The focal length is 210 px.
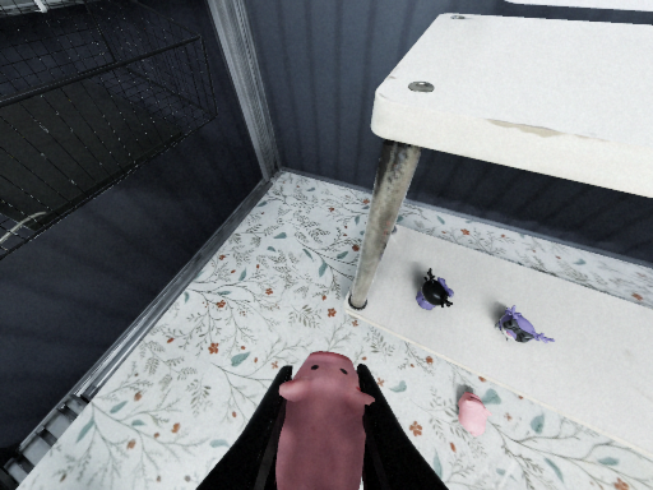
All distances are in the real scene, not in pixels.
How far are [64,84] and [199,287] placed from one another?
342 millimetres

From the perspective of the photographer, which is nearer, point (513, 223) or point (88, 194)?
point (88, 194)

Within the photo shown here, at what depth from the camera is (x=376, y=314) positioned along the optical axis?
1.033 ft

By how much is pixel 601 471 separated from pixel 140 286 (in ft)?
2.514

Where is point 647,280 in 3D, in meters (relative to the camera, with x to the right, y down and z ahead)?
(0.618, 0.068, 0.404)

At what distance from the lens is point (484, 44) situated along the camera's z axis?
0.429 ft

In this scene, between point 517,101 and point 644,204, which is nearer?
point 517,101

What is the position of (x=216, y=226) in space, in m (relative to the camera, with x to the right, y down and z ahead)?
(-0.291, -0.049, 0.553)

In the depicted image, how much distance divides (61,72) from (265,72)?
33.2cm

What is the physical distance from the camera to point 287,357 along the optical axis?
343mm

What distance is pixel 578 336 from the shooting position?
293 mm

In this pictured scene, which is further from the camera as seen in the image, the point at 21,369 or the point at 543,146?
the point at 21,369

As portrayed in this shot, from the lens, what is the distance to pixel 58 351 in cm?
33.7

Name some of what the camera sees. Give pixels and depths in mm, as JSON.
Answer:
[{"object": "purple plastic toy", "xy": [512, 326], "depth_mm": 266}, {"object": "pink plastic toy", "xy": [318, 405], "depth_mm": 69}, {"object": "black wire basket", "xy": [26, 96], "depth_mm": 128}]

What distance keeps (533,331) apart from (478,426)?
0.464ft

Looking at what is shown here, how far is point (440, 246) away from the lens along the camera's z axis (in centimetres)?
38.0

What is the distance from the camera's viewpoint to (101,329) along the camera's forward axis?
1.264 ft

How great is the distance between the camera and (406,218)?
1.648ft
